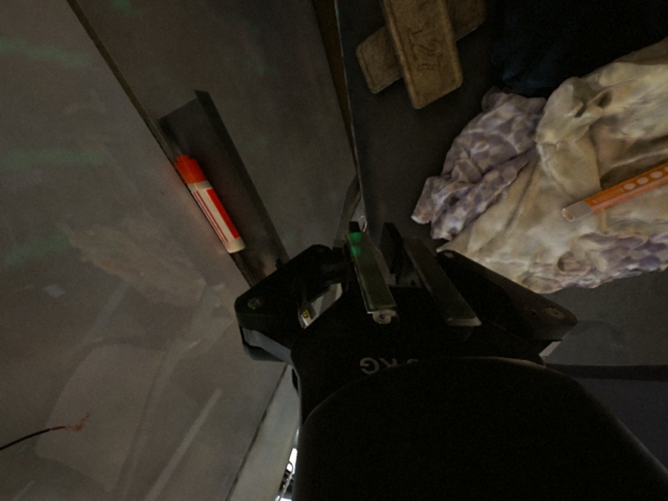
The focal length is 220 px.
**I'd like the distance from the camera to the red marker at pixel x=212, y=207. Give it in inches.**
10.8 in

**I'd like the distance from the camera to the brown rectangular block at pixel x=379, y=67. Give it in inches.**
10.2 in

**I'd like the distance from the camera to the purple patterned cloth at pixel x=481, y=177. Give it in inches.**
11.8 in

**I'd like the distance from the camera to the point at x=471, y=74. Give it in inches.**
10.5 in

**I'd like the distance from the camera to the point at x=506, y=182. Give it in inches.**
11.1 in

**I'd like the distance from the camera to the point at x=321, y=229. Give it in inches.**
24.0 in

